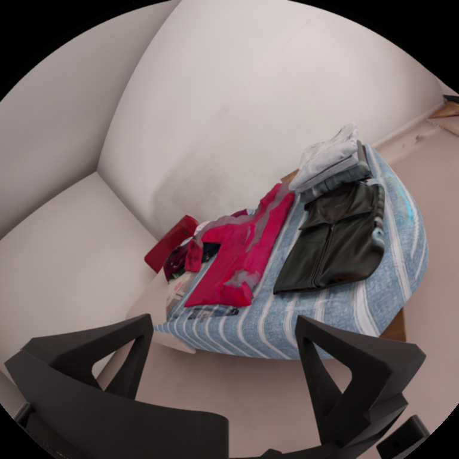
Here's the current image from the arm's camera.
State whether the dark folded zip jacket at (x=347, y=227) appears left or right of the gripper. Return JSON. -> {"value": "right"}
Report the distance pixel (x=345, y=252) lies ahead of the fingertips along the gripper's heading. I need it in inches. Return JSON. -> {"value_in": 8.4}
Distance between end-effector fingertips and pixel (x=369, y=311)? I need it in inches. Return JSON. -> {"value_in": 13.0}
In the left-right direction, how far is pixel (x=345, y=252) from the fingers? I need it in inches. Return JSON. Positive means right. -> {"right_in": 8.6}
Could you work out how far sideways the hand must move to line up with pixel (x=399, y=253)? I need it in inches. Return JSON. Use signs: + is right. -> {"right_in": 13.0}
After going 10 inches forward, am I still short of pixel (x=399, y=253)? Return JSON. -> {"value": false}
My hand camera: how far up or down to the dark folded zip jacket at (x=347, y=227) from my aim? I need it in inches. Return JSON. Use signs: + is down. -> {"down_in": -0.2}
